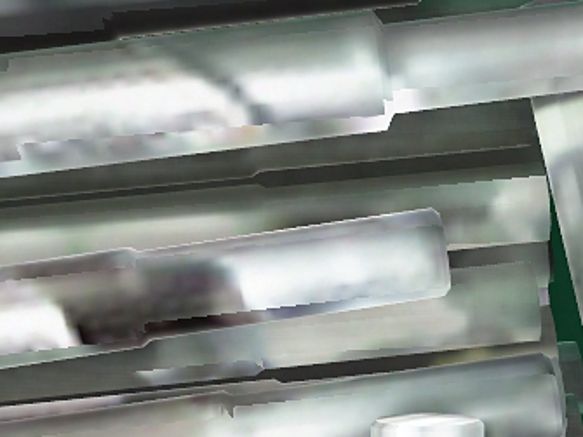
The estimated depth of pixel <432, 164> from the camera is 16 centimeters.
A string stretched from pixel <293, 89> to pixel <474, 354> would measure 5 centimeters.
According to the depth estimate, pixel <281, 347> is 15 centimeters from the camera.
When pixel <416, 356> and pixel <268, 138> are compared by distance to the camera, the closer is pixel <268, 138>.
